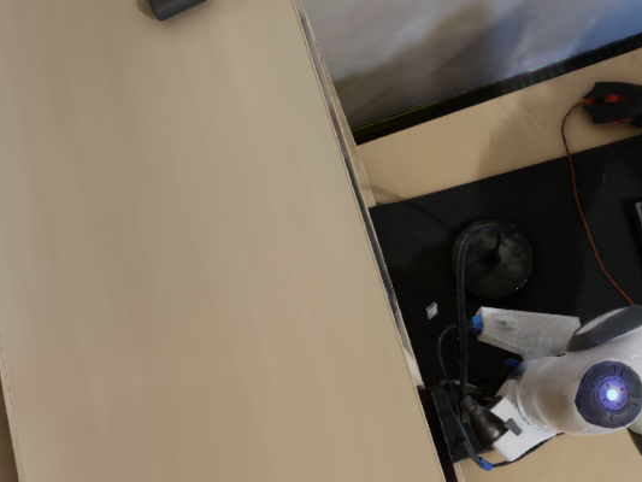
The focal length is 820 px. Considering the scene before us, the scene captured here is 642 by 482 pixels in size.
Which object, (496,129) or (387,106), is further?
(387,106)

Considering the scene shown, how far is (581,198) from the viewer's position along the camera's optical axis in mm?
1257

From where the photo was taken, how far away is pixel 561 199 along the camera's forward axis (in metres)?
1.261

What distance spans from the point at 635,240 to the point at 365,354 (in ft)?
2.829

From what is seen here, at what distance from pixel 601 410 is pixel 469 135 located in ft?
1.942

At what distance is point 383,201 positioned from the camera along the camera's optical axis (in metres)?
1.311

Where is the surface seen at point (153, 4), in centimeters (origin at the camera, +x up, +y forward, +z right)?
(16.1, 55.8, -11.4)

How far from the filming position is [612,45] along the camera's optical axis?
210.8cm

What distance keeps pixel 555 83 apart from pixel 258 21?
86.6cm

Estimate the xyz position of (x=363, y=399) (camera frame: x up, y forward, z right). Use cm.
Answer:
(-9.5, 48.9, 2.5)

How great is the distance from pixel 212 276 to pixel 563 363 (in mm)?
504

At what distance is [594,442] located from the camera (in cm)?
117.7

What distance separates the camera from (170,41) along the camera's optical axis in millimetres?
566

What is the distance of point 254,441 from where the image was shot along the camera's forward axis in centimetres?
49.4

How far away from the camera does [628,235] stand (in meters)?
1.233

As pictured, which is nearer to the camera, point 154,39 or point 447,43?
point 154,39

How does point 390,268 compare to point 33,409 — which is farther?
point 390,268
